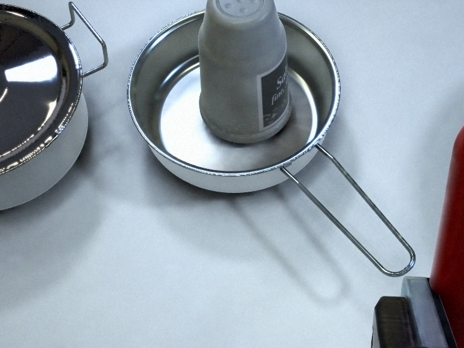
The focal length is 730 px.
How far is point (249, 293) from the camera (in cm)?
32.1
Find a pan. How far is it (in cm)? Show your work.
Position in the image: (170, 100)
Edge pixels: (262, 189), (327, 48)
Apparent size = √((327 − 262)² + (189 − 48)²) = 155 px
True size ≈ 7.6 cm
Distance from the camera = focal length × true size ÷ apparent size = 730 × 7.6 ÷ 155 = 35.8 cm
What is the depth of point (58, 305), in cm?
31.7
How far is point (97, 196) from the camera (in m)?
0.342
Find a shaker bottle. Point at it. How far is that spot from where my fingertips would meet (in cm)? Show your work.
Where the fingertips would meet: at (456, 317), depth ≈ 16.8 cm
Shaker bottle: at (236, 58), depth ≈ 30.6 cm
Ahead = object depth − fingertip depth = 30.6 − 16.8 = 13.8 cm
Right of the fingertips ≈ -5.9 cm
Down from the fingertips ≈ -9.2 cm
Straight-line distance = √(ahead² + right² + down²) = √(13.8² + (-5.9)² + (-9.2)²) = 17.6 cm
